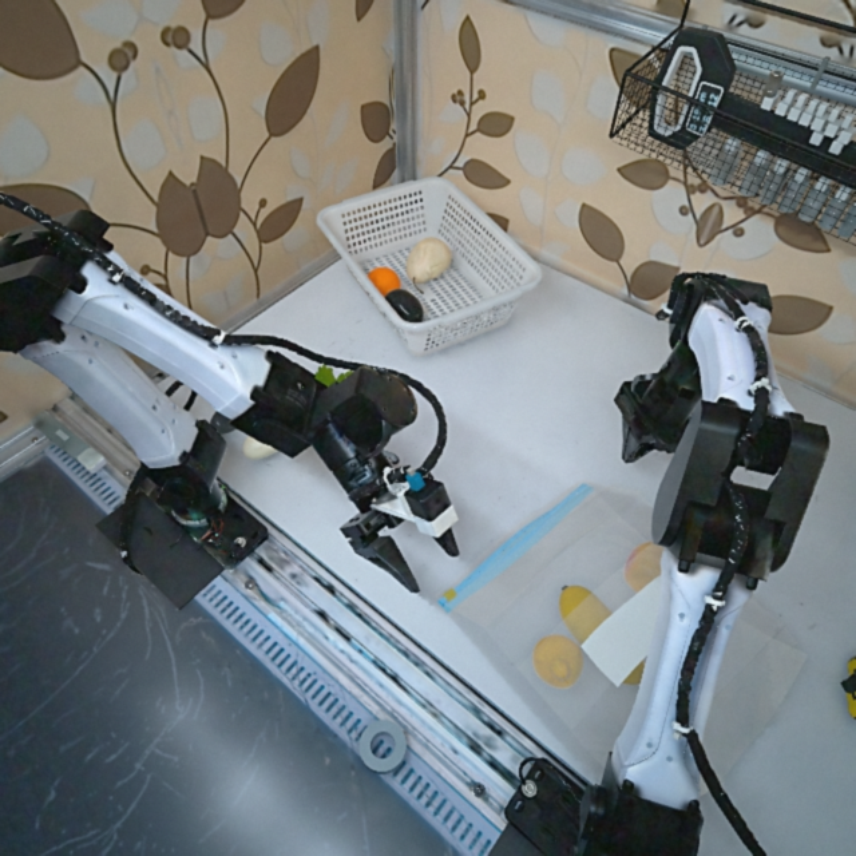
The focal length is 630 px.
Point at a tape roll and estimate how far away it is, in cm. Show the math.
Pixel: (389, 729)
Endpoints: (360, 746), (406, 746)
Span in pixels = 406 - 360 = 46 px
True span: about 4.7 cm
Distance from the camera = focal length * true span / span in pixels = 630 * 4.7 / 46 = 64.4 cm
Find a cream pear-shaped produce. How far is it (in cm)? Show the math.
Pixel: (424, 264)
Endpoints: (410, 279), (445, 242)
Span in pixels = sqrt((445 - 410)^2 + (279 - 242)^2) = 51 px
True span: about 8.8 cm
Distance from the camera = focal length * true span / span in pixels = 630 * 8.8 / 51 = 108.7 cm
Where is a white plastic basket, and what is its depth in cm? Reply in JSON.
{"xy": [329, 216], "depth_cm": 108.5}
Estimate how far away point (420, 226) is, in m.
1.184
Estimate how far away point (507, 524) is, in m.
0.830
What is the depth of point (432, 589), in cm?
77.3
